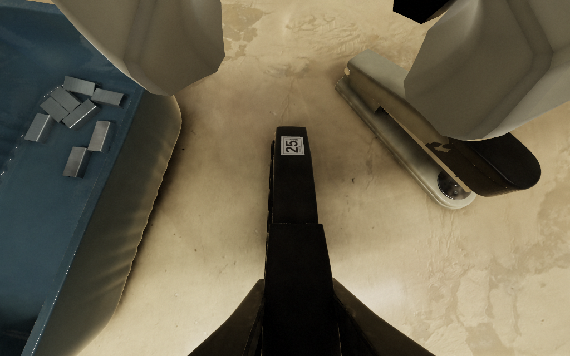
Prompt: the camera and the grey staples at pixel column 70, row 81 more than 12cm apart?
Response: Yep

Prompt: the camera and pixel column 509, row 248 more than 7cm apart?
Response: Yep

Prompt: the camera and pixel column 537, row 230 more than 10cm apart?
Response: Yep

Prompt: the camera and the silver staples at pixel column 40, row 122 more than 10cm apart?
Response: Yep

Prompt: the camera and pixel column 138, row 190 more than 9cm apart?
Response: Yep

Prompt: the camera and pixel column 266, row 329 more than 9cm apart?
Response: Nope

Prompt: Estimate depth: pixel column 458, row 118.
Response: 1.4cm

